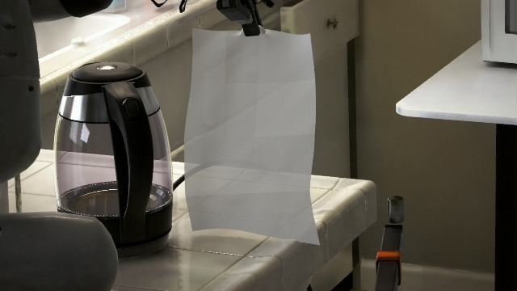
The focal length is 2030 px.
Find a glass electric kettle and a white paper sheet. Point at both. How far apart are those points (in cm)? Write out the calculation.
Glass electric kettle: pixel (128, 170), depth ≈ 265.0 cm
White paper sheet: pixel (254, 141), depth ≈ 275.7 cm
Offset across the image ≈ 16.8 cm
Depth offset = 275.7 − 265.0 = 10.7 cm
Total distance = √(offset across the image² + depth offset²) = √(16.8² + 10.7²) = 19.9 cm
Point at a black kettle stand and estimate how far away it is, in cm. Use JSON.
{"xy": [157, 244], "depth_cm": 271.5}
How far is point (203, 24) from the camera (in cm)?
421.3
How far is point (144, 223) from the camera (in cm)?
268.1
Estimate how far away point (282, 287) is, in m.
2.681
